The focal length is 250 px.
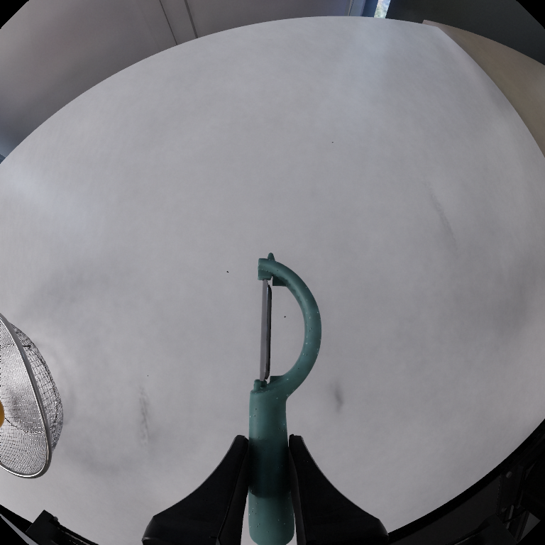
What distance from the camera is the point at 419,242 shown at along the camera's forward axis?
0.208m

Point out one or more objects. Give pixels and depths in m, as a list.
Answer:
- teal green peeler [268,429]: 0.097 m
- silver wire mesh basket [45,423]: 0.129 m

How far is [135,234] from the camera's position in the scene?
0.218m

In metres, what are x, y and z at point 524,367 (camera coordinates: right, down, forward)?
(0.309, 0.117, 0.182)

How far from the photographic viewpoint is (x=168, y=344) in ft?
0.664

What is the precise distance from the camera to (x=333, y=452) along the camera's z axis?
0.601 feet

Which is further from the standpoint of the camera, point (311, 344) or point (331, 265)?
point (331, 265)

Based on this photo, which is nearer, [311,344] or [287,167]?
[311,344]

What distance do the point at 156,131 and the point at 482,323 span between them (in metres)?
0.413

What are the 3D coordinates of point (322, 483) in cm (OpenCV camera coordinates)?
(1.8, 7.6, 6.7)

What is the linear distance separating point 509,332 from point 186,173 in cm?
39.3

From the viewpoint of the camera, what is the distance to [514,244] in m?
0.204

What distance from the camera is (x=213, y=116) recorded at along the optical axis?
23.5 centimetres

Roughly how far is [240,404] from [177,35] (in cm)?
94.1

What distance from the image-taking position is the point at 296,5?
48.4 cm

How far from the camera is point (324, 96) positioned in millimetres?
236

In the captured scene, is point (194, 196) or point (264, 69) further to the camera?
point (264, 69)

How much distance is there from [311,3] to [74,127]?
0.826 m
